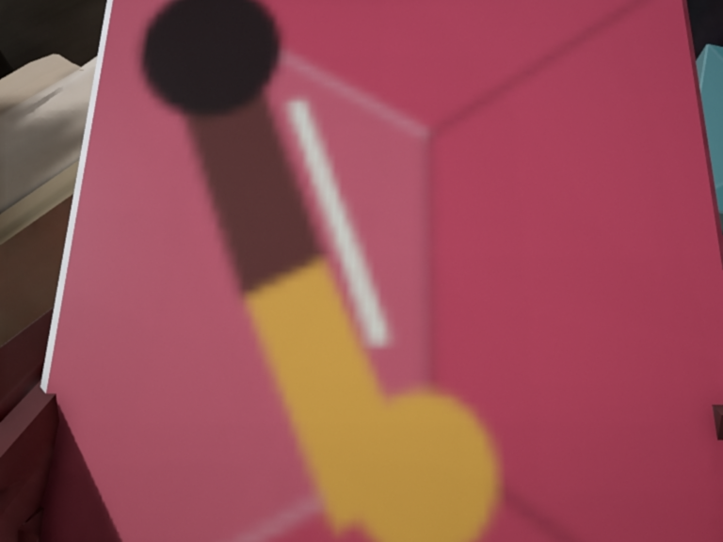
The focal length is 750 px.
Query: Check: point [503, 3] nearer than 8.9 centimetres to camera?
Result: Yes.
Query: Please give distance of point [475, 434] from point [306, 0]. Use cm.
Result: 3.9 centimetres.
Query: How far away from the viewer does point [163, 87] sit in cm?
Result: 6.1 centimetres.
Query: At what distance from the camera does point [205, 394] appear in cm?
Result: 5.2 centimetres.
